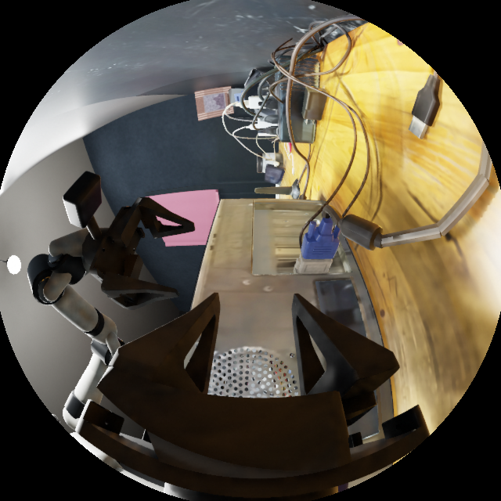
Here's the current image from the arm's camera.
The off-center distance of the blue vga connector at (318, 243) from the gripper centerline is 5.4 cm to the right.
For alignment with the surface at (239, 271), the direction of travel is left.
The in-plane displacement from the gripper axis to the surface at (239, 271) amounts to 1.7 cm to the left and 1.8 cm down.
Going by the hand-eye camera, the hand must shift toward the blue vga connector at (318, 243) up.
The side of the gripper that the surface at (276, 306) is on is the right.
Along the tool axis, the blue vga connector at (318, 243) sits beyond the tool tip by 5.0 cm.
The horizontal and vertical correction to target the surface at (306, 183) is 11.0 cm to the right and 5.4 cm up.
